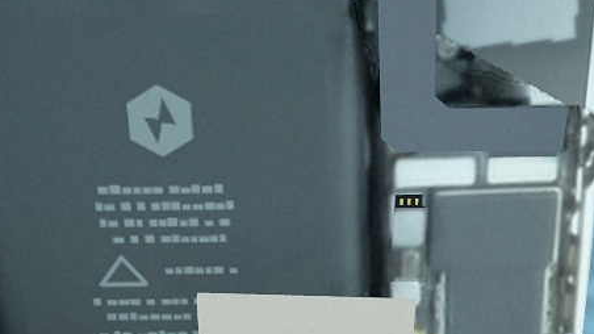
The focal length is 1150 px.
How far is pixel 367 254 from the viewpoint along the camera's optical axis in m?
0.12

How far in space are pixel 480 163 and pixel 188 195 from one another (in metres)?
0.03

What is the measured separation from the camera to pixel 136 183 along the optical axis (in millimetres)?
121

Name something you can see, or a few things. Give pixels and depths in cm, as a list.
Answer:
- light grey angular plate (224, 333): 10.2 cm

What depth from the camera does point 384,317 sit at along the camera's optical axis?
0.328 feet

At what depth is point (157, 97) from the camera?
0.382 ft

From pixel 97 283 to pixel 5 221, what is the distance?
0.47 inches

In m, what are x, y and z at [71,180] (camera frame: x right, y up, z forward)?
(-0.024, -0.001, 0.121)

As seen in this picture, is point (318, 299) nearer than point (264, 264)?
Yes

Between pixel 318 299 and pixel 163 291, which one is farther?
pixel 163 291

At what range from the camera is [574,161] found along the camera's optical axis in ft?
0.39

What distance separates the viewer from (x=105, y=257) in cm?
12.5

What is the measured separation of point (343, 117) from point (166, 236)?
23 mm

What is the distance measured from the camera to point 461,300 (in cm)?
12.7

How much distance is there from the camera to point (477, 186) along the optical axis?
12.1 cm

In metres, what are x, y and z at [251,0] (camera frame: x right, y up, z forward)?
(-0.004, 0.016, 0.112)

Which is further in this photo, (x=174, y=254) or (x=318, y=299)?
(x=174, y=254)

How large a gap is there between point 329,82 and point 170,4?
18 mm
